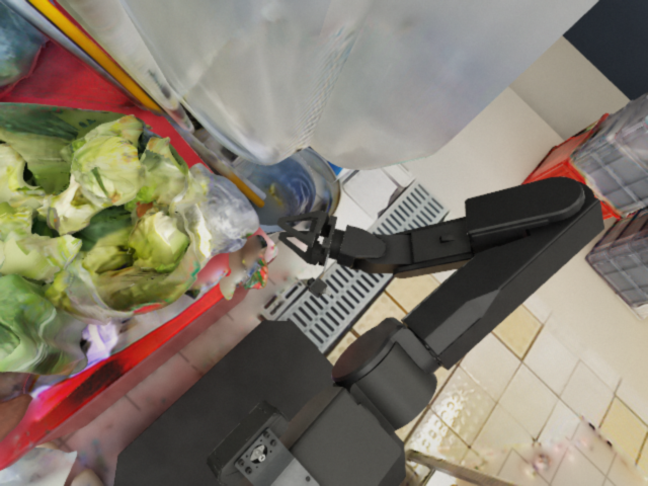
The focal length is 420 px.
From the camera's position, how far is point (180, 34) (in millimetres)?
524

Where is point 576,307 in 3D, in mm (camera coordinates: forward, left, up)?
(1862, -1128, -287)

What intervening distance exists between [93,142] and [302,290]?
986mm

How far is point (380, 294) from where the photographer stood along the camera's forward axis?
161.7cm

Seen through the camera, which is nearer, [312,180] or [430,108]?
[430,108]

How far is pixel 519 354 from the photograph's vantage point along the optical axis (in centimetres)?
170.5

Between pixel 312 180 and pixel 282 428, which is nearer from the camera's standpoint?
pixel 282 428

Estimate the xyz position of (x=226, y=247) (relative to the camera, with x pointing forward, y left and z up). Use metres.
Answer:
(0.814, 0.191, -0.009)

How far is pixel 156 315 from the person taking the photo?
33.50 inches

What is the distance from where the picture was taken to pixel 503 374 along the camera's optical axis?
5.436ft

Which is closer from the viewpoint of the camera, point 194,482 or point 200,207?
point 200,207

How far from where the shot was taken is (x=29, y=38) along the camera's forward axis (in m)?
0.892

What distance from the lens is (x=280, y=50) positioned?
0.458 metres

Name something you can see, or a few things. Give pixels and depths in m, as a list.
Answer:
- grey pole (110, 33): 0.246 m

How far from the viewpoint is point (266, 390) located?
1160 mm

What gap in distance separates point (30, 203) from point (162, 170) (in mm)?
210

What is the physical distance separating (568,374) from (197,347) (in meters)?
1.496

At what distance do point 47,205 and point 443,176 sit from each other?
1.586 m
